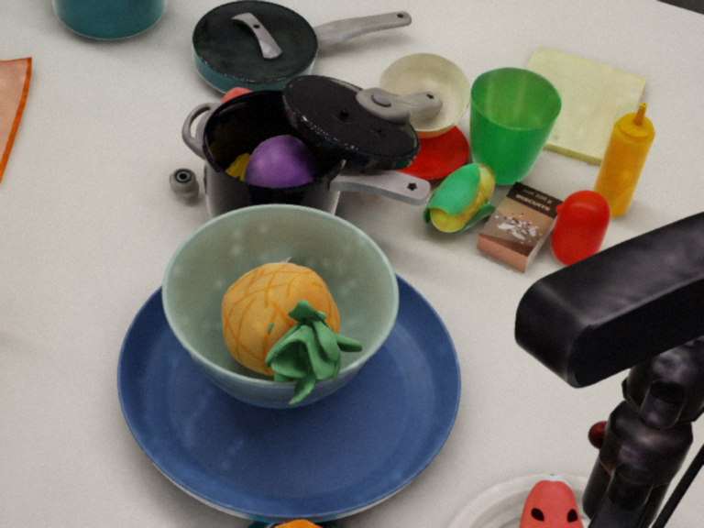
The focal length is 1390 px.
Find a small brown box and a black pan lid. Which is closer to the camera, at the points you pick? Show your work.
Small brown box: at (506, 236), depth ≈ 114.5 cm
Black pan lid: at (253, 35), depth ≈ 126.7 cm
Compare the depths: 114.5 < 126.7
Closer: small brown box
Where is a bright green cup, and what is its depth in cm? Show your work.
Position in the image: (509, 102)
Opposite edges: (470, 108), (546, 141)
Size in the image = √((546 - 470)² + (141 - 108)²) = 83 px
Actual size ≈ 7.0 cm
Distance = focal length · actual size / size in the image = 1390 · 7.0 / 83 = 117.2 cm
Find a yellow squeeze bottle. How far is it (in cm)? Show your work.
Position in the image: (621, 154)
Opposite edges: (605, 152), (644, 165)
Size in the image = √((644 - 605)² + (165 - 152)²) = 41 px
Actual size ≈ 3.4 cm
Distance = focal length · actual size / size in the image = 1390 · 3.4 / 41 = 115.3 cm
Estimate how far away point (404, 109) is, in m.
1.16
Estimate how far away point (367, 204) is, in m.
1.18
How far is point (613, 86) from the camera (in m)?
1.29
